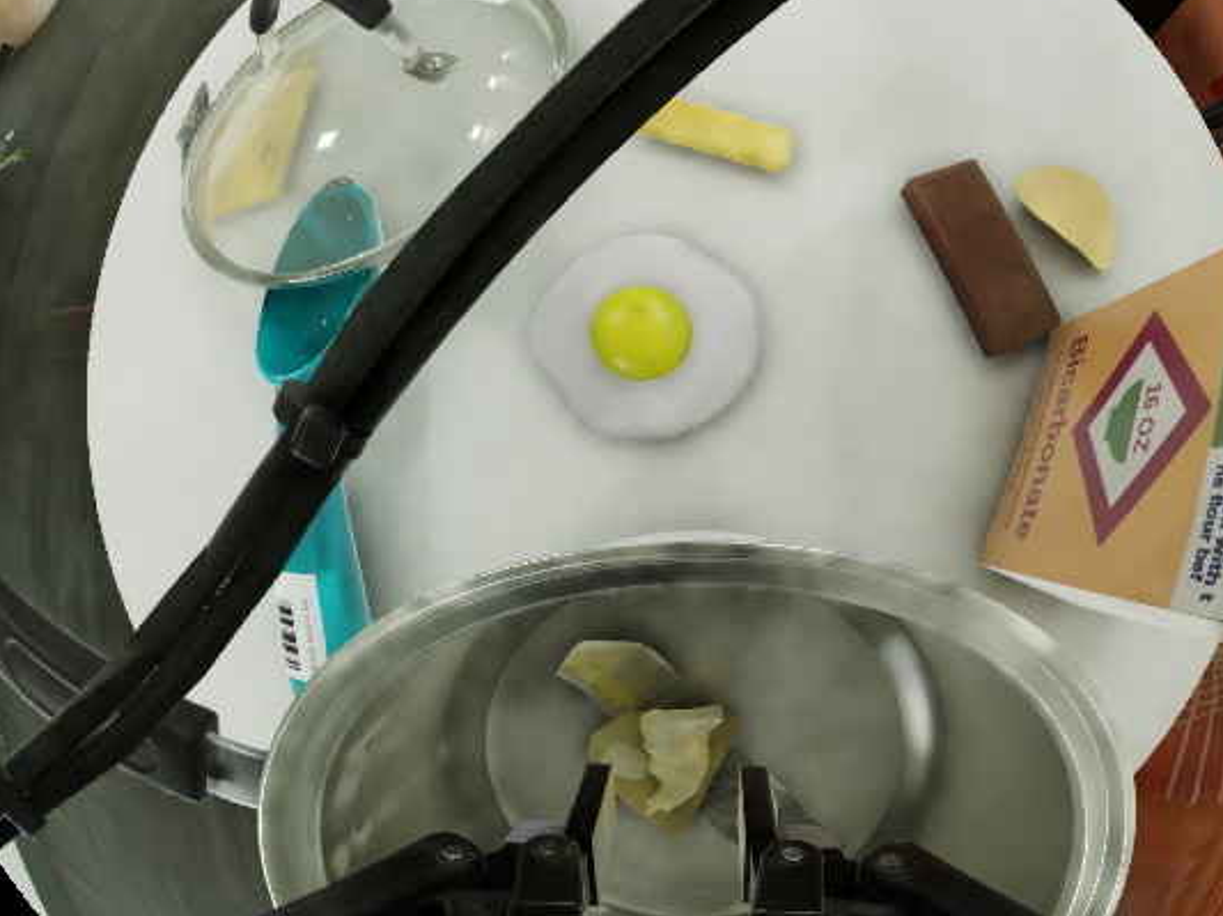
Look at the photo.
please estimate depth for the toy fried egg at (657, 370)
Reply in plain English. It's roughly 0.172 meters from the lens.
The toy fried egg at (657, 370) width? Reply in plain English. About 0.066 meters.
